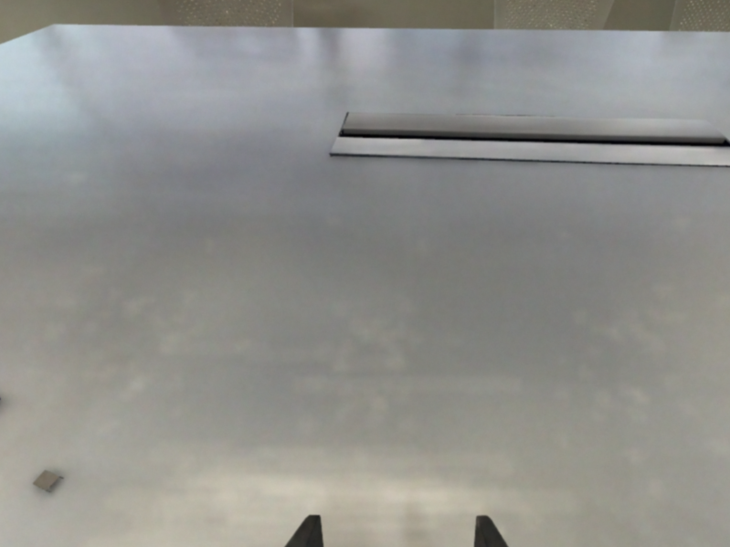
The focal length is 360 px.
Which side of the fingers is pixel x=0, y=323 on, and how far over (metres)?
Left 0.363 m

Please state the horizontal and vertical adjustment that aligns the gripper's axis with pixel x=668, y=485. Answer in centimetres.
Right 17.2 cm, down 11.2 cm

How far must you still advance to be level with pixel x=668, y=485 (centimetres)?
Approximately 11.4 cm

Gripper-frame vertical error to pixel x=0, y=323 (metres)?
Down 0.050 m

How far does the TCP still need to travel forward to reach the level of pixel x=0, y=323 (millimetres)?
Approximately 225 mm

